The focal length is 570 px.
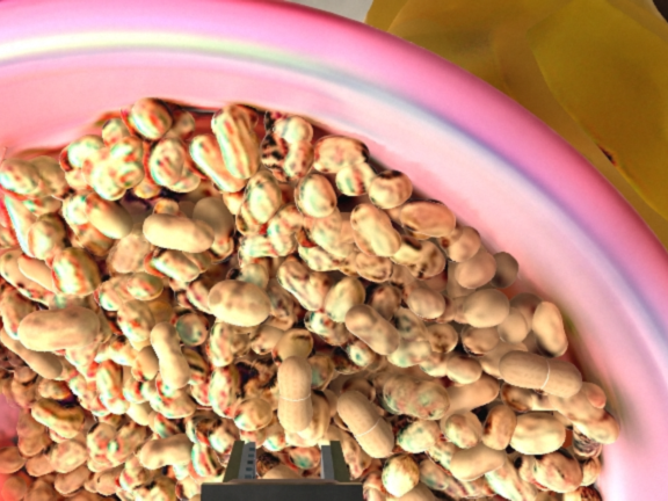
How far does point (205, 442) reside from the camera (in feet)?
0.777

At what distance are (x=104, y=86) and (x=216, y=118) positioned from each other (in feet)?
0.124

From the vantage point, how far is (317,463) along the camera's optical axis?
0.246 meters

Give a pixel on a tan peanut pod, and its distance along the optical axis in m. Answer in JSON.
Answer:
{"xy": [290, 386], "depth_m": 0.217}

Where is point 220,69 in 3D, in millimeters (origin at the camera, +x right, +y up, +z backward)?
(-33, 52, -162)

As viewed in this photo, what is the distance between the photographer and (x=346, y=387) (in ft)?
0.782

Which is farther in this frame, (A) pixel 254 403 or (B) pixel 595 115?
(B) pixel 595 115

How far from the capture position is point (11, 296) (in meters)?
0.255

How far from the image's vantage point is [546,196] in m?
0.171

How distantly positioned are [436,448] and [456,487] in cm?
2.0

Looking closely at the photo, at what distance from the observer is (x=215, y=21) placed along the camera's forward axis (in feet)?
0.509

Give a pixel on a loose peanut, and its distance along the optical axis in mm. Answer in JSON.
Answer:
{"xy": [195, 239], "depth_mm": 207}

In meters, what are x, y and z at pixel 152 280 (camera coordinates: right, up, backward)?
(-0.072, -0.012, -0.222)

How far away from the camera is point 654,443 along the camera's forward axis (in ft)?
0.678

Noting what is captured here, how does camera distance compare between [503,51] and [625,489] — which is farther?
[503,51]

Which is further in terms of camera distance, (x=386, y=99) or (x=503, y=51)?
(x=503, y=51)

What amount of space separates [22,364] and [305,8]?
242 millimetres

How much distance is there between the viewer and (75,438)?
298 mm
